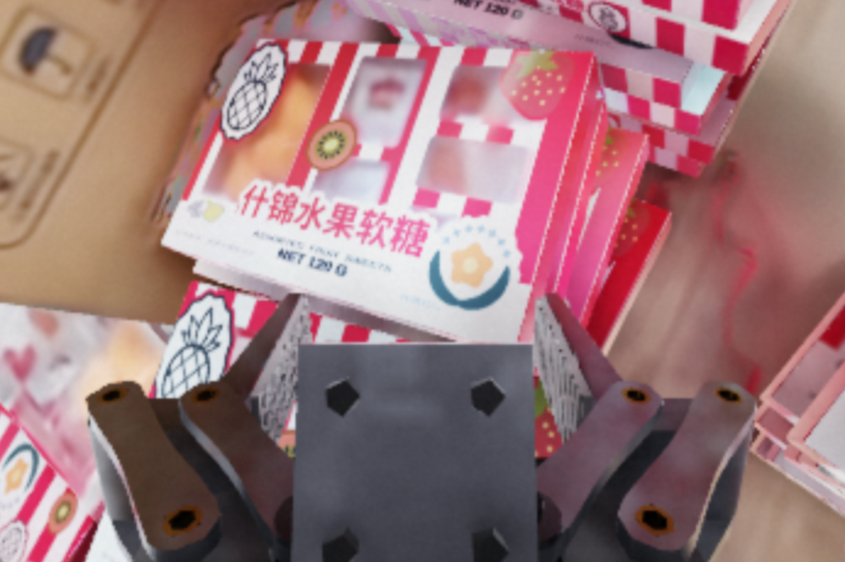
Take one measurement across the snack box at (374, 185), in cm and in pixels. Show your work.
True size ≈ 13.3 cm
Edges: (343, 305), (412, 44)
Apparent size = √((412 − 343)² + (305 − 44)²) = 270 px
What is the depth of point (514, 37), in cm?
26.6
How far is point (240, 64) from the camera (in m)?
0.316
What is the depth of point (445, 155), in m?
0.241
